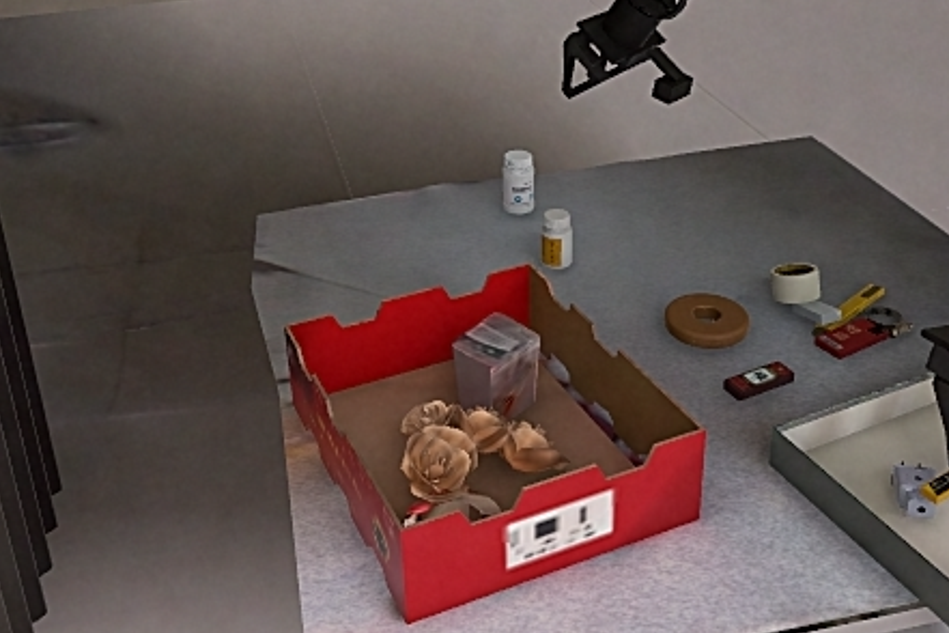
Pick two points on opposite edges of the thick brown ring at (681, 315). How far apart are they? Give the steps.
Real size ≈ 8.6 cm
Opposite edges: (664, 320), (750, 320)
Apparent size = 750 - 664 = 86 px
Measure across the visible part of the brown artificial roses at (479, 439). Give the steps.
Real size ≈ 11.7 cm
Opposite edges: (402, 461), (533, 425)
Apparent size = √((533 - 402)² + (461 - 425)²) = 136 px
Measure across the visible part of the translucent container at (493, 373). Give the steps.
Real size ≈ 7.9 cm
Opposite edges: (454, 363), (537, 369)
Apparent size = √((537 - 454)² + (369 - 363)²) = 83 px
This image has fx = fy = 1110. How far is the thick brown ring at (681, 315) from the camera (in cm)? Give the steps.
Depth = focal length × real size / apparent size = 1110 × 8.6 / 86 = 111.0 cm
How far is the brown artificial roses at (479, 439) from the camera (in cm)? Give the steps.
Depth = focal length × real size / apparent size = 1110 × 11.7 / 136 = 95.5 cm
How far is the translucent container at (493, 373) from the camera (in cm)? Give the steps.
Depth = focal length × real size / apparent size = 1110 × 7.9 / 83 = 105.7 cm
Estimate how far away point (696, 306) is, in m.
1.17
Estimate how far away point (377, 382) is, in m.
1.10
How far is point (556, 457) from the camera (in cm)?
93.4
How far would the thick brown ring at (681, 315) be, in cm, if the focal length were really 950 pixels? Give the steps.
Depth = focal length × real size / apparent size = 950 × 8.6 / 86 = 95.0 cm
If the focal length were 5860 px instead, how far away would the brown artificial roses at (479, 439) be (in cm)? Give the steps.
Depth = focal length × real size / apparent size = 5860 × 11.7 / 136 = 504.1 cm
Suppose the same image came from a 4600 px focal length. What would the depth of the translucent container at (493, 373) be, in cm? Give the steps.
Depth = focal length × real size / apparent size = 4600 × 7.9 / 83 = 437.8 cm
